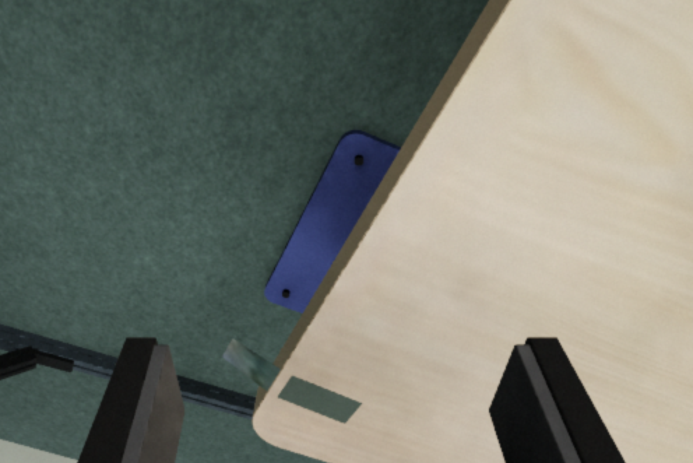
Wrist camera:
How far forward until the jaws are level with pixel [433, 140]? Reply in plain English.
Measured along the approach axis, the fingertips are short of pixel [433, 140] by 9.0 cm.

Is pixel [646, 39] less than 6.9 cm from the gripper's fingertips?
No.

So if I just push forward from here, do I pass within 2 cm of pixel [433, 140]?
No.

How far must I translate sideways so my jaws align with pixel [639, 37]? Reply in plain English.
The lateral move that lines the hand up with pixel [639, 37] is 9.6 cm right.

